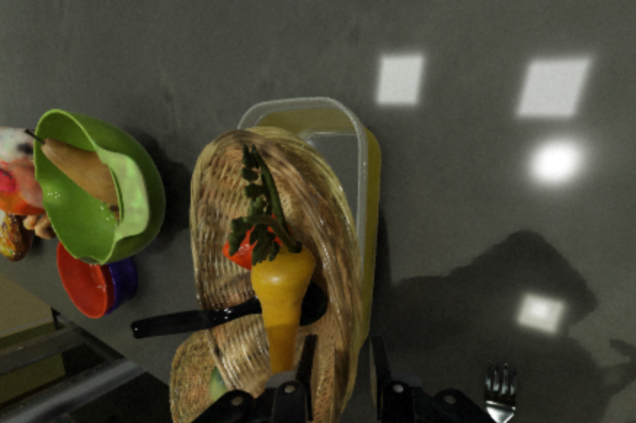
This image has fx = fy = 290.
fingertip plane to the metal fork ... 7.1 centimeters
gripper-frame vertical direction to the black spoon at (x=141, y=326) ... down
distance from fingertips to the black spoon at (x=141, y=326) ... 24.0 centimeters
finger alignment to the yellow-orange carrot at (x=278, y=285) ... left 3.9 centimeters; up 2.9 centimeters
